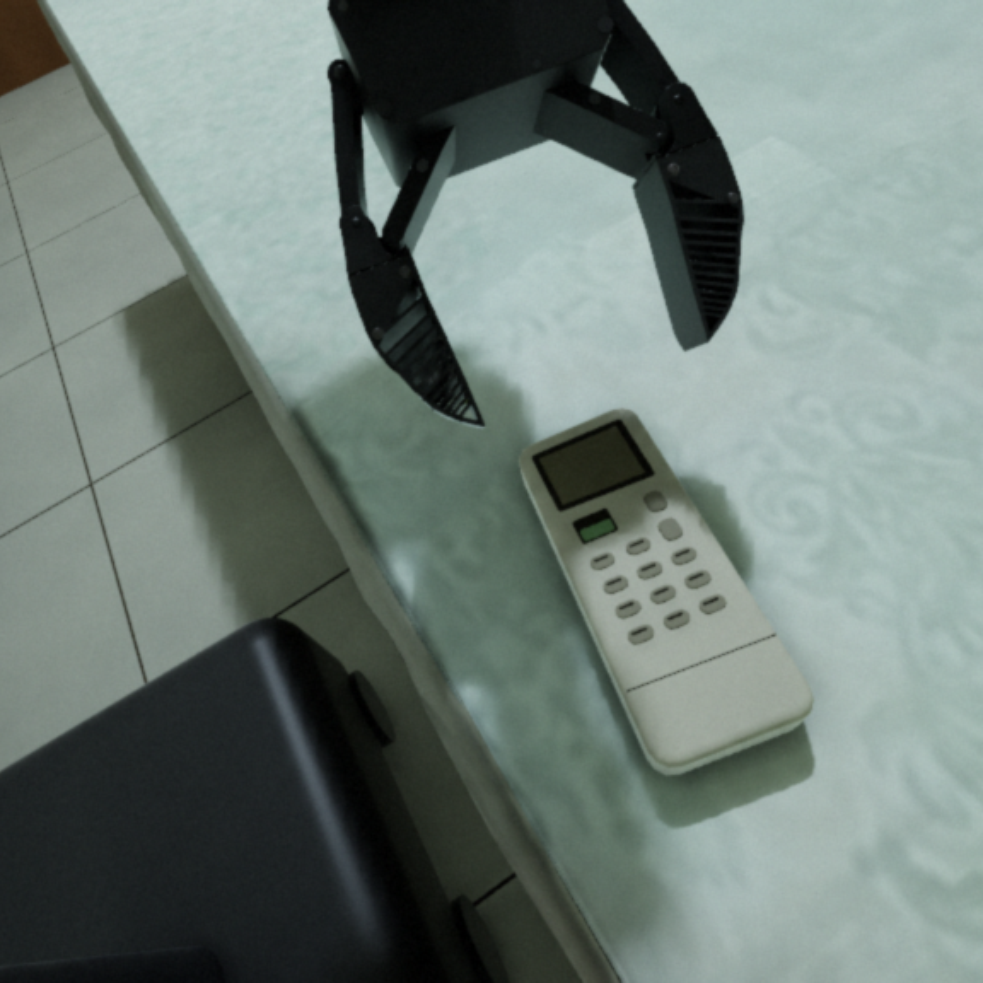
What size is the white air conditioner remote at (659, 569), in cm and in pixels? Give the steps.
Actual size ≈ 13.9 cm
Edge pixels: (592, 418), (740, 750)
Size in pixels = √((740 − 592)² + (750 − 418)²) = 363 px
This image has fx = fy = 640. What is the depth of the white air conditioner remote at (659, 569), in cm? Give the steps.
Distance = focal length × actual size ÷ size in pixels = 640 × 13.9 ÷ 363 = 24.5 cm
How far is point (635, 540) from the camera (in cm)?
24.4
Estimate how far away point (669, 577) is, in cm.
23.4
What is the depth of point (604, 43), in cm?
19.3
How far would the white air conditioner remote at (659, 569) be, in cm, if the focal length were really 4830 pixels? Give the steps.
Distance = focal length × actual size ÷ size in pixels = 4830 × 13.9 ÷ 363 = 185.0 cm
